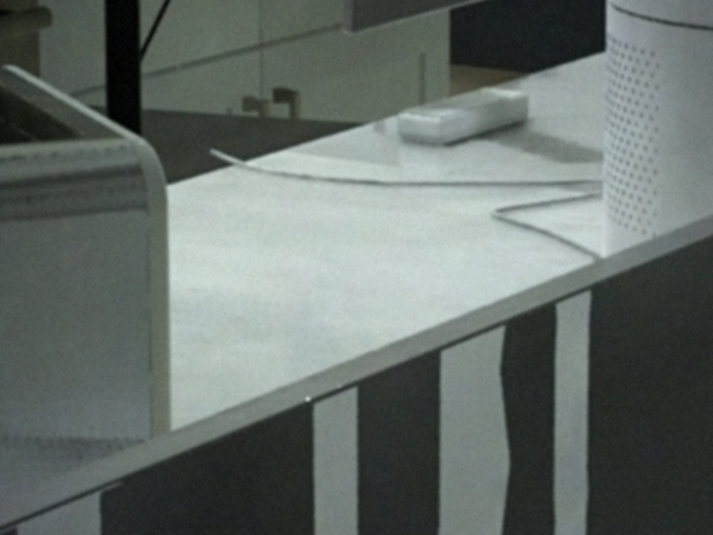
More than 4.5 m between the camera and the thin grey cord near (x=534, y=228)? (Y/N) N
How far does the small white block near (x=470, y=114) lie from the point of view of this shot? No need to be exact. about 2.5 m
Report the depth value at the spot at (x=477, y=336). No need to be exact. about 1.4 m
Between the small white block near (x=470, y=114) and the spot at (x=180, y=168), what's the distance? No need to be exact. about 0.9 m
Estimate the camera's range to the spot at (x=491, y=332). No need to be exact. about 1.5 m
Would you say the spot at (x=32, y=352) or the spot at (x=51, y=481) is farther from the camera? the spot at (x=32, y=352)
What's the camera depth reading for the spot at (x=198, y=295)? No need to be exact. about 2.1 m
